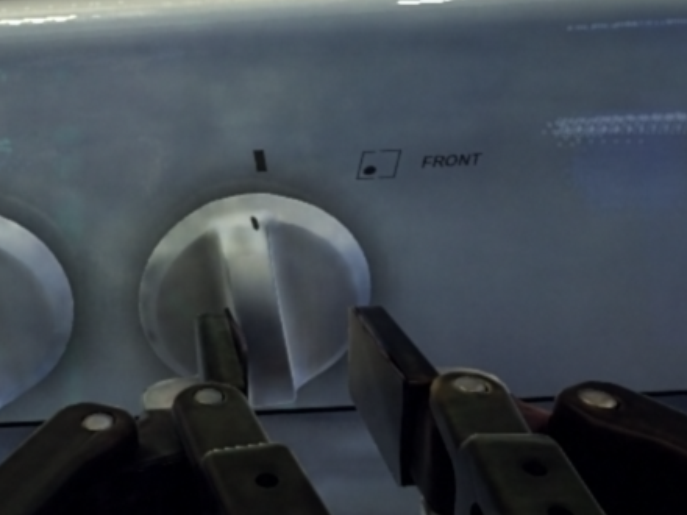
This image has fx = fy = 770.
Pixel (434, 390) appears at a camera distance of 133mm.
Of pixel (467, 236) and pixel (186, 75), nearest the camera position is pixel (186, 75).
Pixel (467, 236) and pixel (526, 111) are 35mm apart.
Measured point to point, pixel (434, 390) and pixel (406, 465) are 20mm apart.
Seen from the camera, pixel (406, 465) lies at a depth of 145mm.
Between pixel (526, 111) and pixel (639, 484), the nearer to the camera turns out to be pixel (639, 484).
